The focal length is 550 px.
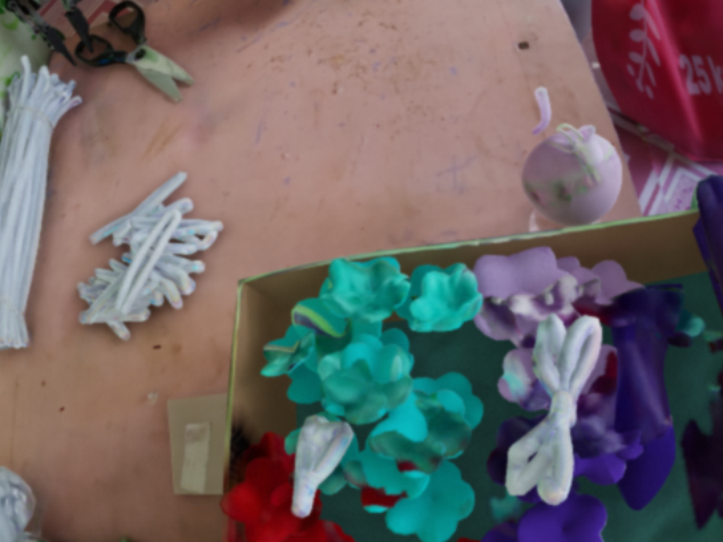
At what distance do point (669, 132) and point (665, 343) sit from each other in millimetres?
704

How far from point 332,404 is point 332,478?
36 mm

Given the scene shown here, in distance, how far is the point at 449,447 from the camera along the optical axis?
21.0 centimetres

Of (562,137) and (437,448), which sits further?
(562,137)

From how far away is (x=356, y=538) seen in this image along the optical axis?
0.782 ft

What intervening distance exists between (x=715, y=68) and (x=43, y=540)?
907mm

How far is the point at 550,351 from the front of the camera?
20.4 cm

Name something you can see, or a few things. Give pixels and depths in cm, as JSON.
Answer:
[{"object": "purple flower", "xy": [609, 469], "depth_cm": 18.0}]

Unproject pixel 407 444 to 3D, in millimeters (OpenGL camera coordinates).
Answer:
(19, -69, -211)

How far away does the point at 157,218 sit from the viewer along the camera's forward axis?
1.412 feet

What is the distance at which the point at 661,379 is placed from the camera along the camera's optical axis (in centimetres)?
19.7

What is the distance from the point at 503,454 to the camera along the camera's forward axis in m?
0.206

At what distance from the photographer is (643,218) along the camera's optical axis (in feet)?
0.684

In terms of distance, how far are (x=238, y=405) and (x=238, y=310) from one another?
1.78 inches

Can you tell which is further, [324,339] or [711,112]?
[711,112]

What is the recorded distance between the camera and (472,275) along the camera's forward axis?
0.715ft

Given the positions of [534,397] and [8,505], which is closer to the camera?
[534,397]

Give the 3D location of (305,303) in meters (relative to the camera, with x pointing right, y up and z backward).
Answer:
(-0.025, -0.015, -0.245)
